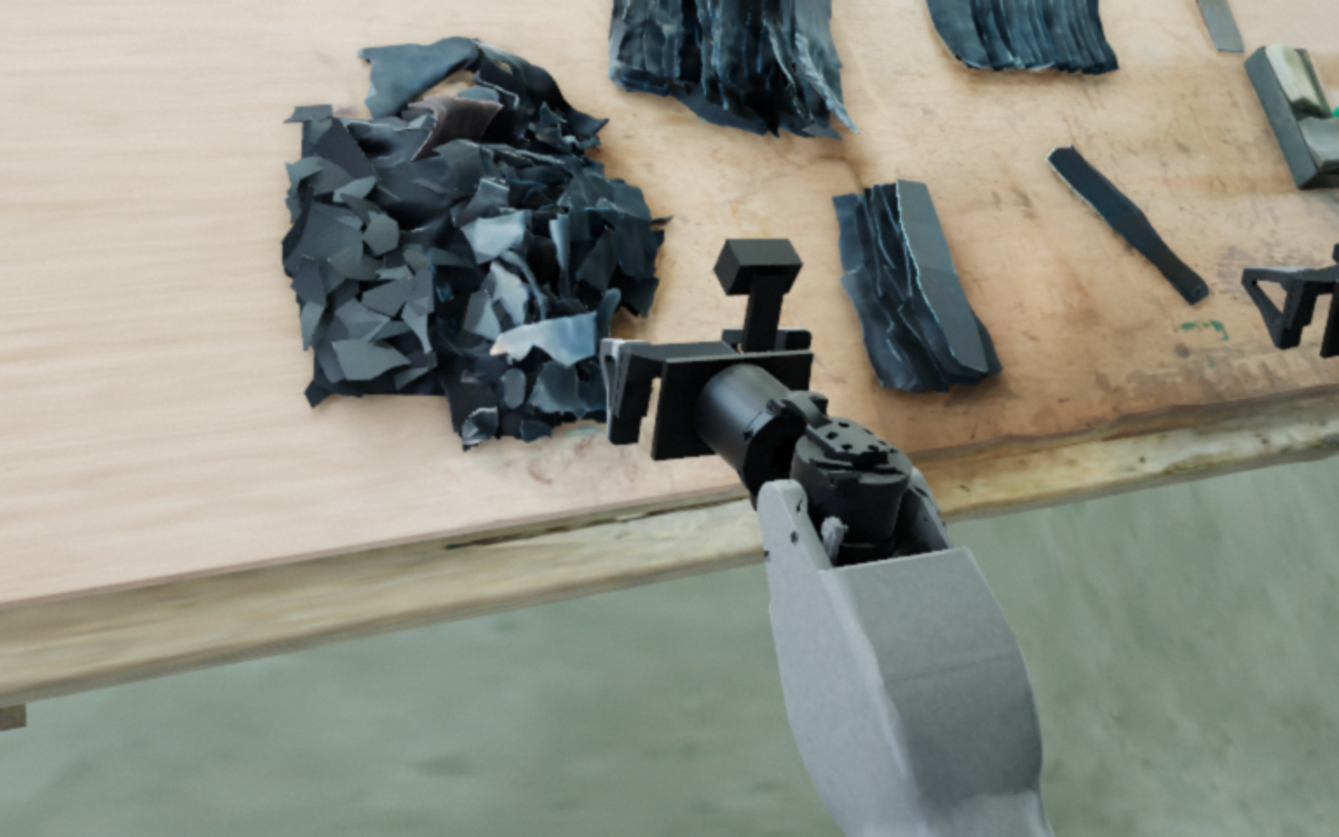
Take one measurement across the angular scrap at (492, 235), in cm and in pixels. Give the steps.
Physical span ≈ 4.8 cm
Edge pixels: (471, 245), (526, 219)
Apparent span = √((526 − 471)² + (245 − 219)²) = 61 px
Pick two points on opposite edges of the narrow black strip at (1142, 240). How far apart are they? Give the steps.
Physical span ≈ 19.8 cm
Edge pixels: (1054, 148), (1191, 292)
Apparent span = √((1191 − 1054)² + (292 − 148)²) = 199 px
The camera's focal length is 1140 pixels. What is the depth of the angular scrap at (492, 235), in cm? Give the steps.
Distance from the camera = focal length × physical span ÷ apparent span = 1140 × 4.8 ÷ 61 = 89.7 cm
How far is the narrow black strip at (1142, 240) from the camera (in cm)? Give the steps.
Distance from the camera = focal length × physical span ÷ apparent span = 1140 × 19.8 ÷ 199 = 113.4 cm
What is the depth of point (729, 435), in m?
0.65
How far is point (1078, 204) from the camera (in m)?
1.16
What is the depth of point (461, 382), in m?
0.89
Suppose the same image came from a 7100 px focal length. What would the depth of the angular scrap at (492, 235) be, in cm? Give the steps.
Distance from the camera = focal length × physical span ÷ apparent span = 7100 × 4.8 ÷ 61 = 558.7 cm
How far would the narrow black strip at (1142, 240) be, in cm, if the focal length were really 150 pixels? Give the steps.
Distance from the camera = focal length × physical span ÷ apparent span = 150 × 19.8 ÷ 199 = 14.9 cm
